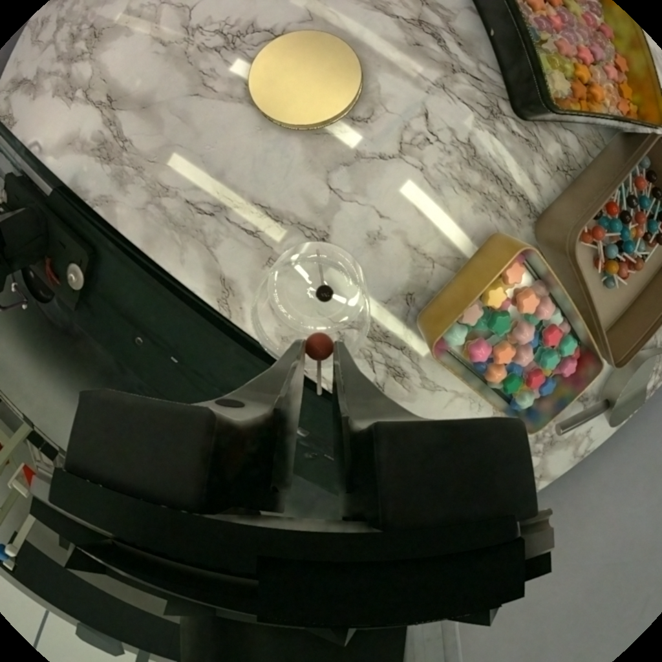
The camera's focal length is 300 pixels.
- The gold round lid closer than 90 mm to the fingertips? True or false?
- false
